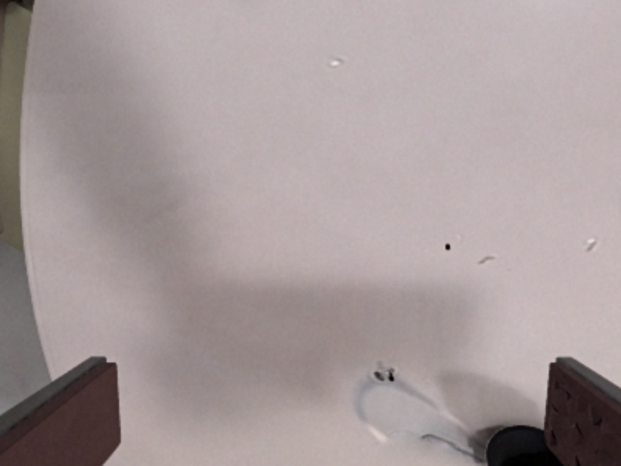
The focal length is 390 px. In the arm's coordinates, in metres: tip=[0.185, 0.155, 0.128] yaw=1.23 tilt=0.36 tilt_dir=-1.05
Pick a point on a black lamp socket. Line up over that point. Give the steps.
Black lamp socket: at (510, 451)
Spot straight below the gripper: (387, 218)
Gap right in the picture ≈ 0.079 m
Gap up in the picture ≈ -0.135 m
Picture right, in the arm's axes = (cos(yaw), sin(yaw)) = (cos(1.23), sin(1.23)) = (0.334, 0.942)
Picture up, in the arm's axes = (-sin(yaw), cos(yaw)) = (-0.942, 0.334)
Move = gap right × picture right + gap up × picture up = 0.079 × (0.334, 0.942) + (-0.135) × (-0.942, 0.334) = (0.154, 0.029) m
New position = tip + move = (0.185, 0.155) + (0.154, 0.029) = (0.339, 0.184) m
Distance to move = √(0.154² + 0.029²) = 0.157 m
Lined up before moving (within 0.02 m)? 0.157 ≥ 0.02, so no
